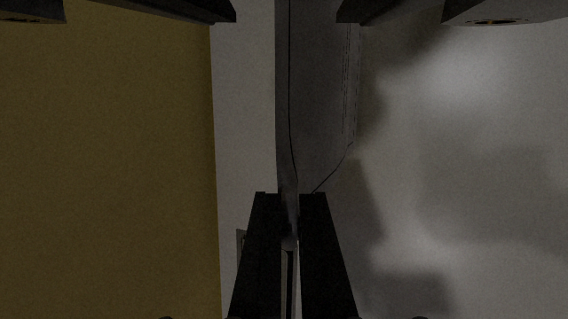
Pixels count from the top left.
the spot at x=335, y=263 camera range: 0.101 m
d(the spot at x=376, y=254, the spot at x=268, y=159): 0.252 m
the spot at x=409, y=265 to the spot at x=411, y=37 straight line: 0.351 m
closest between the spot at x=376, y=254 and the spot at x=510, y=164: The spot at x=510, y=164
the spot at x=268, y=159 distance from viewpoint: 0.512 m
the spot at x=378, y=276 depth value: 0.476 m
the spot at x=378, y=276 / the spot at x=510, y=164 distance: 0.264 m
